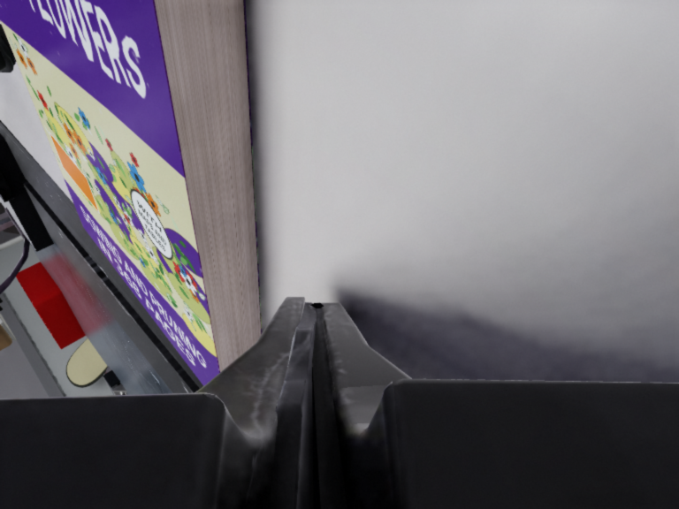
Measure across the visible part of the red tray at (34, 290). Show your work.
True size ~ 15.2 cm
Edges: (28, 267), (74, 342)
Apparent size = sqrt((74 - 28)**2 + (342 - 267)**2) = 88 px
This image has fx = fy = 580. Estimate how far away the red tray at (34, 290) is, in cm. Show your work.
Distance from the camera = focal length * true size / apparent size = 580 * 15.2 / 88 = 100.2 cm
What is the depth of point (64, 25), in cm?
14.9
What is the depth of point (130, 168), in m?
0.168
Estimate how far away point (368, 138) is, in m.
0.106
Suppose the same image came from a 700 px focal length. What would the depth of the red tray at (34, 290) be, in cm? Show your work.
Distance from the camera = focal length * true size / apparent size = 700 * 15.2 / 88 = 120.9 cm
